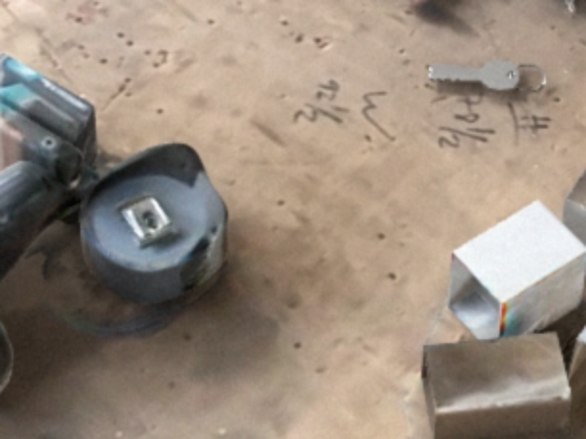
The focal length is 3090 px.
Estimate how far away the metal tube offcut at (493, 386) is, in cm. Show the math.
True size ≈ 8.1 cm
Edges: (425, 394), (566, 379)
Apparent size = √((566 − 425)² + (394 − 379)²) = 142 px
Depth = focal length × true size ÷ apparent size = 3090 × 8.1 ÷ 142 = 176.3 cm
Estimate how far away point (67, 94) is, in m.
1.755
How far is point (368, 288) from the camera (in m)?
1.751
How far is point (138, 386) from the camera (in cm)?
170.0
